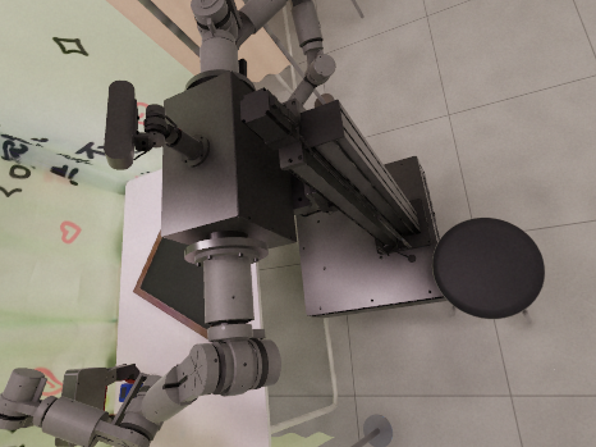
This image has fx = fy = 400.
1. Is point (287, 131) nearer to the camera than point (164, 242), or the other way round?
point (287, 131)
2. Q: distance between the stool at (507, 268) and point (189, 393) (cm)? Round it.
98
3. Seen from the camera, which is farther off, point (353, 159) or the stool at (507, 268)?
stool at (507, 268)
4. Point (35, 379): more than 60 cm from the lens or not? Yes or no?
yes
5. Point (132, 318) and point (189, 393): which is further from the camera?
point (132, 318)
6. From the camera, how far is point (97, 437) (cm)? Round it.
88
